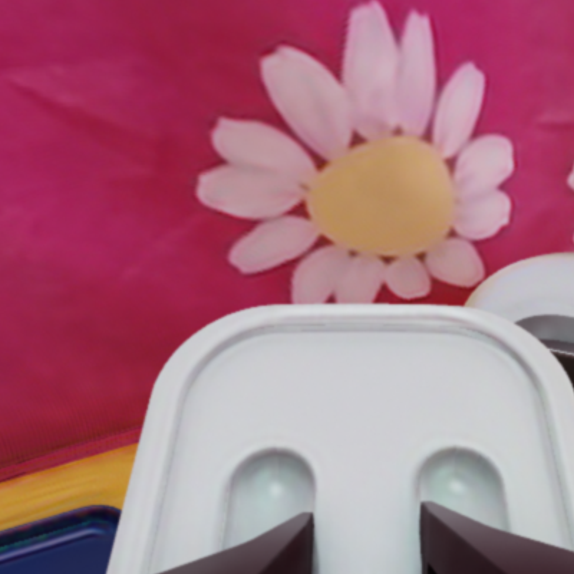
Taking 3 in as the threshold, is the spot at pixel (564, 531) beyond it from the camera? (yes/no)
yes
How far off is the spot at pixel (471, 492) from whoever took this picture?
5.0 in
Looking at this photo, what's the depth of the spot at pixel (251, 477)?
5.3 in
What is the true 3D distance from the spot at pixel (350, 388) to the spot at pixel (564, 531)?
2.3 in
i need the depth for the spot at pixel (336, 495)
4.8 in
